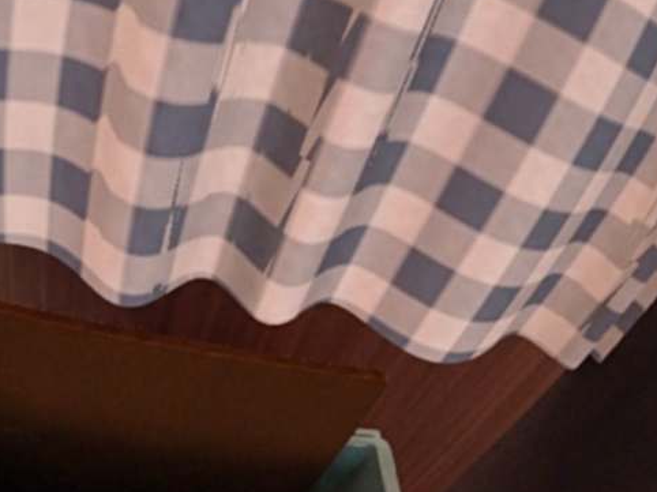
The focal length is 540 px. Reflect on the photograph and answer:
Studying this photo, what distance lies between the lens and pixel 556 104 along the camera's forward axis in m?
0.075

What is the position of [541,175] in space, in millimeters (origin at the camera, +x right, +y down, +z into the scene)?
(35, -11, 82)

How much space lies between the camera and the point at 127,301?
0.088 metres

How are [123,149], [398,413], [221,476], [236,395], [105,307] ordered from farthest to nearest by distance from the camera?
[398,413] > [105,307] > [221,476] > [236,395] > [123,149]

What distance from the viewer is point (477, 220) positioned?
3.49 inches

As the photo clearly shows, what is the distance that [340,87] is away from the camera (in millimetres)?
71

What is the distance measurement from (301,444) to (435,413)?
0.297m

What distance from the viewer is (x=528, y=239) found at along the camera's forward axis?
0.295ft

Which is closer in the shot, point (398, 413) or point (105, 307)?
point (105, 307)

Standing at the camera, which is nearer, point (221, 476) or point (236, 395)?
point (236, 395)

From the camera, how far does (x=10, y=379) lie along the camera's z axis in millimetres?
107

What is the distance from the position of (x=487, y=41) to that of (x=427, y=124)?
0.055ft

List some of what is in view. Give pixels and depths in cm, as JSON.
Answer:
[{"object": "dark brown rectangular panel", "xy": [113, 442], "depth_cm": 12.6}]

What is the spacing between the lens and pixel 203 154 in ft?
0.255

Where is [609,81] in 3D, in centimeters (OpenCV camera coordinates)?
(4.4, -2.5, 7.3)

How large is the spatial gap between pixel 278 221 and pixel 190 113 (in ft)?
0.075

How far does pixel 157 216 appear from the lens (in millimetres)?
78

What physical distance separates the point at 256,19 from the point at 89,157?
33 mm
